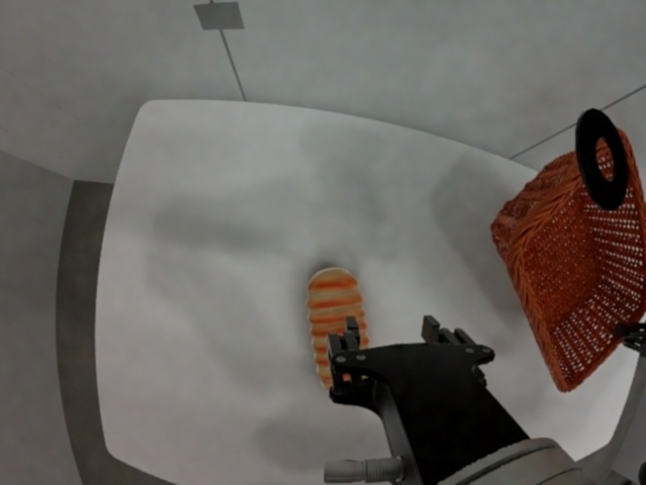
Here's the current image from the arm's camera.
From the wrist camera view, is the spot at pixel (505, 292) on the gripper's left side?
no

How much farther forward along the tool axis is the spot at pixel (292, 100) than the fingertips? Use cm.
16.0 cm.

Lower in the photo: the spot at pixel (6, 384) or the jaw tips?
The spot at pixel (6, 384) is lower in the photo.

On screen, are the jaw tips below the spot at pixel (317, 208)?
Yes.

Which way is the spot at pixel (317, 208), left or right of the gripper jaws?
It's left for the spot at pixel (317, 208).

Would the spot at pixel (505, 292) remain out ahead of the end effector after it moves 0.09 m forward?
yes

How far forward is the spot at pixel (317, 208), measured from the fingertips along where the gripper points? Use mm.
Still 148 mm.

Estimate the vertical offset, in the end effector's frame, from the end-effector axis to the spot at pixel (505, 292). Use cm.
Shift 2.3 cm down.

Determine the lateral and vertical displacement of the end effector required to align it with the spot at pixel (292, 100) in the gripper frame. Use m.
The gripper should go 0.090 m left and 0.232 m up.

